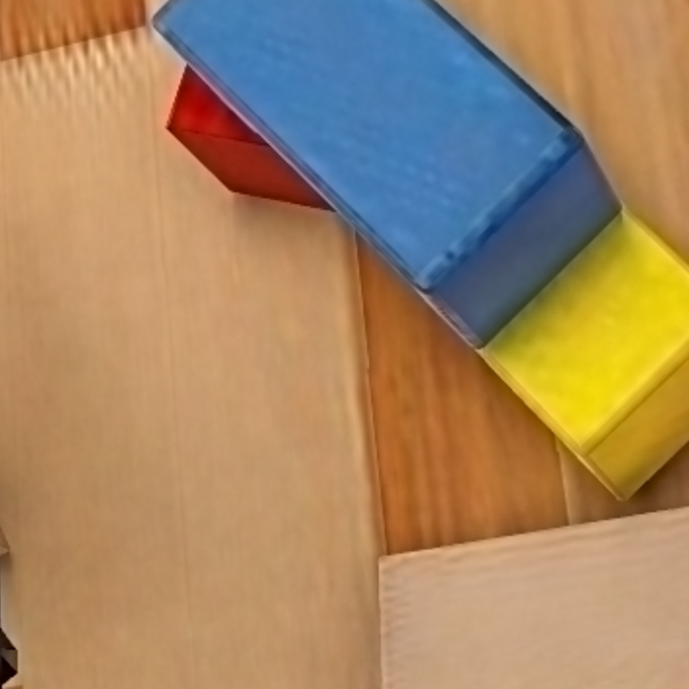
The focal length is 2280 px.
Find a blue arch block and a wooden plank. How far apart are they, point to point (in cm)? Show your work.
Blue arch block: at (320, 87), depth: about 30.8 cm
Wooden plank: at (493, 636), depth: about 32.8 cm
Offset across the image: about 8.2 cm
Depth offset = 32.8 - 30.8 = 2.0 cm
Total distance = sqrt(offset across the image^2 + depth offset^2) = sqrt(8.2^2 + 2.0^2) = 8.4 cm
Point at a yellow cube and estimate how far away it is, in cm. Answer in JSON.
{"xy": [629, 340], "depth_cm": 31.3}
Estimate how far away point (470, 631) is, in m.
0.33
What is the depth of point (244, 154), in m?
0.35
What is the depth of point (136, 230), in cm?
37.8
